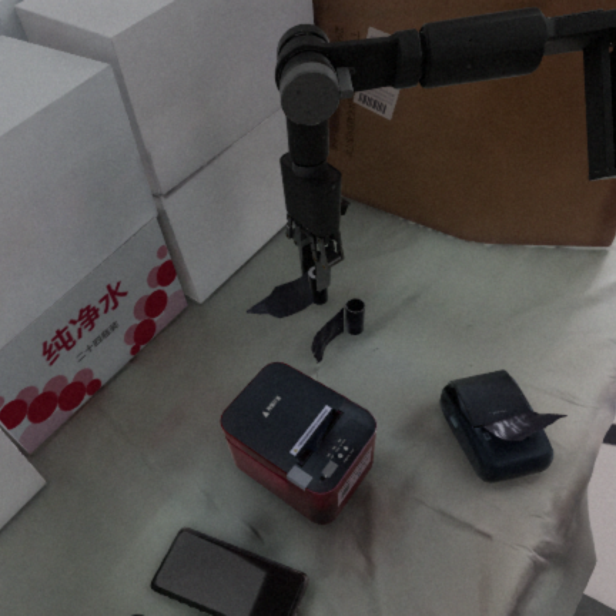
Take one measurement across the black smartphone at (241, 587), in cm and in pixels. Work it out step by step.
True size ≈ 16.5 cm
Edges: (164, 557), (297, 609)
Size in the image = sqrt((297 - 164)^2 + (609 - 557)^2) = 143 px
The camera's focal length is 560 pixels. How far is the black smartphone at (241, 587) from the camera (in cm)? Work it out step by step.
Distance from the camera = focal length * true size / size in the image = 560 * 16.5 / 143 = 64.6 cm
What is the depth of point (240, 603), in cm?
61.6
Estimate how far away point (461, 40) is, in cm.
51.5
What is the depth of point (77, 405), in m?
0.836
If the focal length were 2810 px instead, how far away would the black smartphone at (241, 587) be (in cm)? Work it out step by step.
Distance from the camera = focal length * true size / size in the image = 2810 * 16.5 / 143 = 324.2 cm
